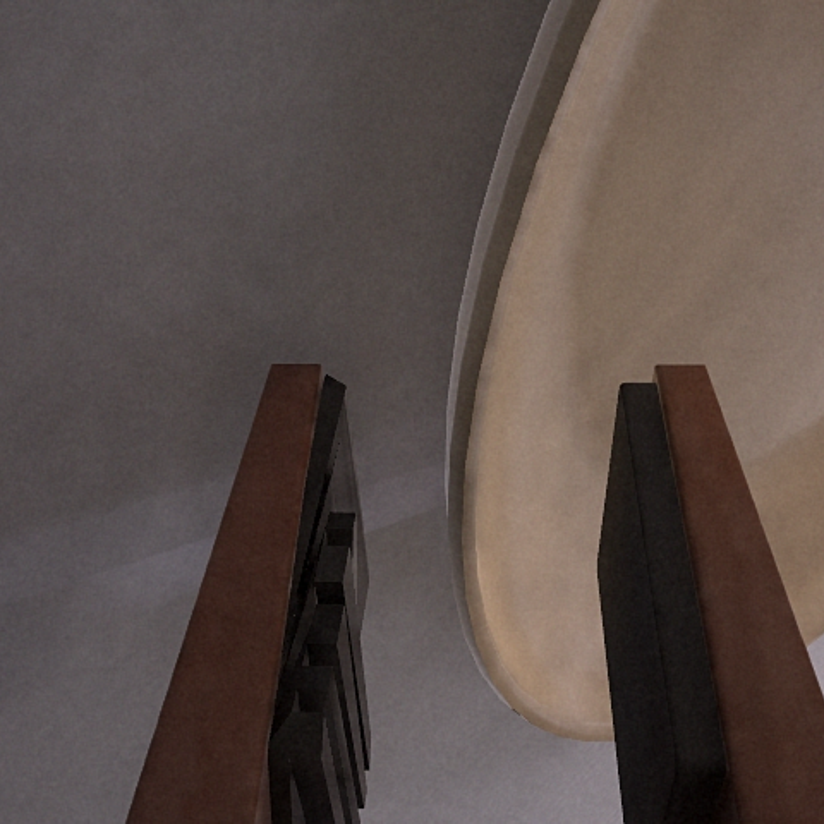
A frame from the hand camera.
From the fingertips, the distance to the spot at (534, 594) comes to 4.9 cm.
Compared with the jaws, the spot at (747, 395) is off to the right.
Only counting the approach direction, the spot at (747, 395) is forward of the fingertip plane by 6.3 cm.
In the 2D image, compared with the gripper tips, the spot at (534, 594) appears lower.
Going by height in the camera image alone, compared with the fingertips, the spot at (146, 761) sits lower.
